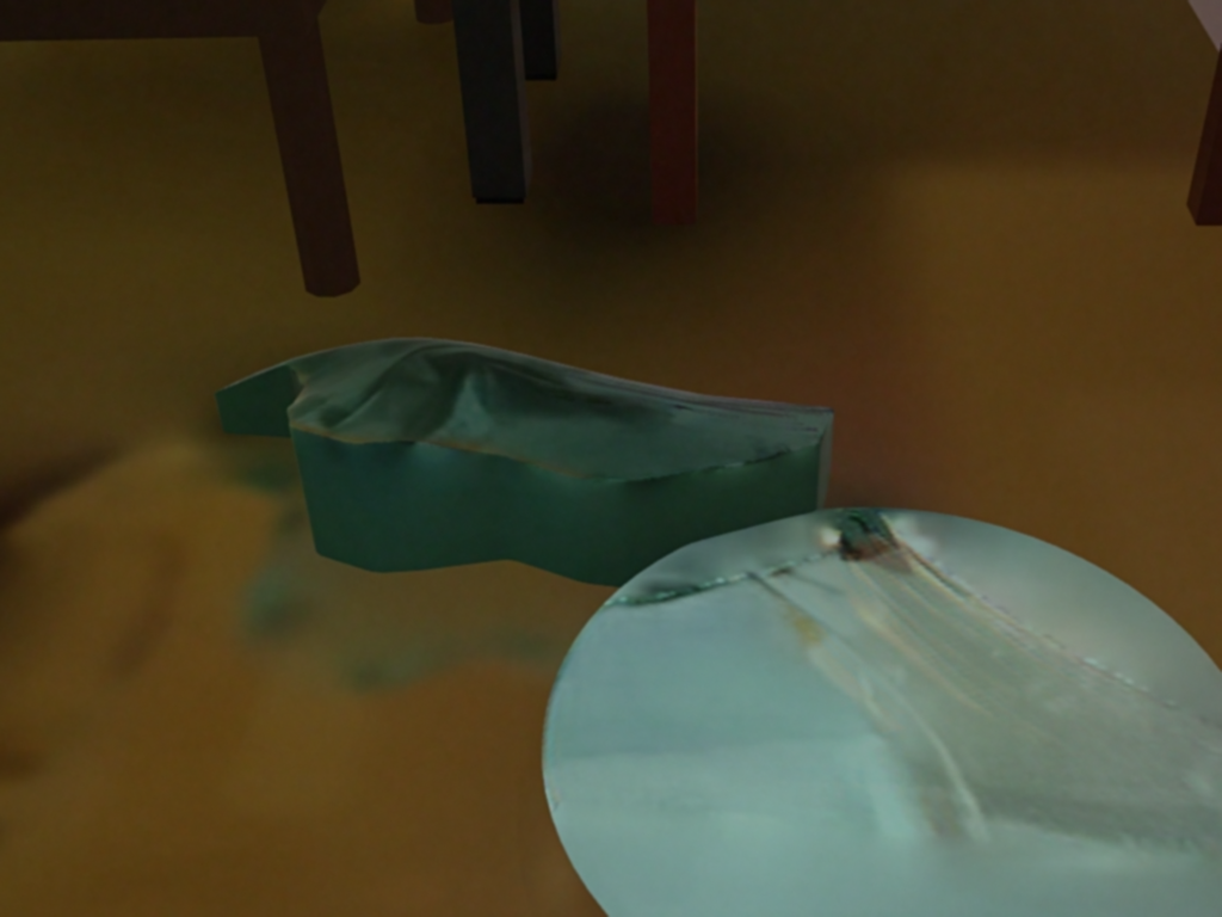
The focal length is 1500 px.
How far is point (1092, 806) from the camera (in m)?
0.79
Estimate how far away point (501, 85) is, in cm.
133.6
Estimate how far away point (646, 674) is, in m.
0.88
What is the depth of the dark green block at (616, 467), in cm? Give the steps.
Physical size ≈ 34.5 cm
Edges: (293, 448), (829, 481)
Size in the image = √((829 - 293)² + (481 - 448)²) = 537 px
Depth = focal length × physical size / size in the image = 1500 × 34.5 / 537 = 96.4 cm
